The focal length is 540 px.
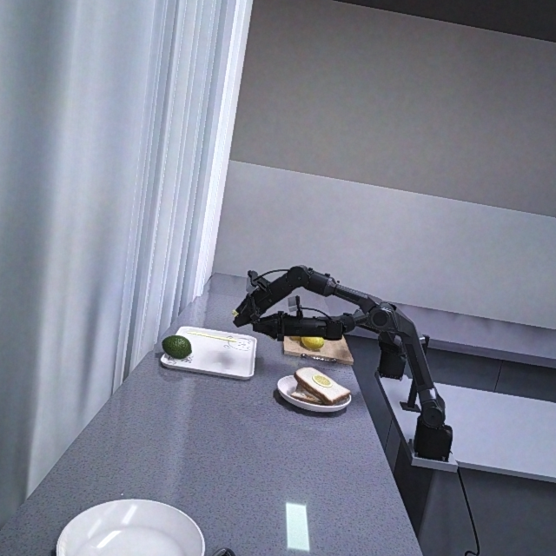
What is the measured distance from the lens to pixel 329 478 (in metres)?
1.082

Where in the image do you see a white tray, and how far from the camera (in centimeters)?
(240, 355), 167.9 centimeters

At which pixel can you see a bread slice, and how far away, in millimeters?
(337,393), 1403 millimeters

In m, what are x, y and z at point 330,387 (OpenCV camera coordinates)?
(0.137, 0.286, 1.416)

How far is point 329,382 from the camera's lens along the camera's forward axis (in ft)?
4.712

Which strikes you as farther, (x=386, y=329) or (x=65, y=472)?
(x=386, y=329)

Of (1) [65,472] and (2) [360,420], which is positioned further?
(2) [360,420]

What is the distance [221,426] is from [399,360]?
38.62 inches

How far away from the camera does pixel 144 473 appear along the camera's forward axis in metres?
0.991

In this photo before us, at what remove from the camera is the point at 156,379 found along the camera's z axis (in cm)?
140.7

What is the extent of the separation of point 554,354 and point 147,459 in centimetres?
200.7

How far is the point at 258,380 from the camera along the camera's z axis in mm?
1521

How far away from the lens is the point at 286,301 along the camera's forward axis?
2.524 metres

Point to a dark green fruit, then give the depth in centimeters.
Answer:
[182, 351], 153.9 centimeters

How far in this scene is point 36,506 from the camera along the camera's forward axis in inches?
33.52

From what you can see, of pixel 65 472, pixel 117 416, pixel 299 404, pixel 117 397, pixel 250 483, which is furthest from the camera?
pixel 299 404

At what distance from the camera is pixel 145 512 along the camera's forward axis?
0.840 metres

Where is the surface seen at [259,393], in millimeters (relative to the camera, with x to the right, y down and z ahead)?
(-49, 303, 1433)

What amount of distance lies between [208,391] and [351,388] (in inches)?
17.10

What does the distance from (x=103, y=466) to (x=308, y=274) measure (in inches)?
28.55

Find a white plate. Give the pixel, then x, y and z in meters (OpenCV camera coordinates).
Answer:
(286, 384), at (0.023, 0.290, 1.483)
